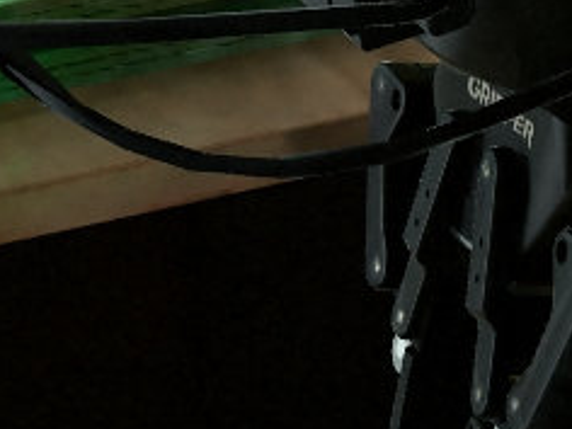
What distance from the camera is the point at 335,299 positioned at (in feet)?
5.585

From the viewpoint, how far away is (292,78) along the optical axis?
5.550 feet

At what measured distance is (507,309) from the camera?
116.7cm

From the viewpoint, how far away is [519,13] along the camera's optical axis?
1.134 meters

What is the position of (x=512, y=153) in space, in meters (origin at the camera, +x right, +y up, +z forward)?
(0.055, 0.015, 1.162)

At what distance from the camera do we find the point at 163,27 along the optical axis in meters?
1.018

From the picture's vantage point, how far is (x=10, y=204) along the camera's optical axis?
63.98 inches

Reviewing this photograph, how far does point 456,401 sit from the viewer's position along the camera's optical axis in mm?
1225

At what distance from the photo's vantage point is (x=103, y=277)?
1687mm

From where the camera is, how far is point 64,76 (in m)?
1.690

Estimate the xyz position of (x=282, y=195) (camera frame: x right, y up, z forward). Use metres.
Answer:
(-0.001, 0.007, 1.678)
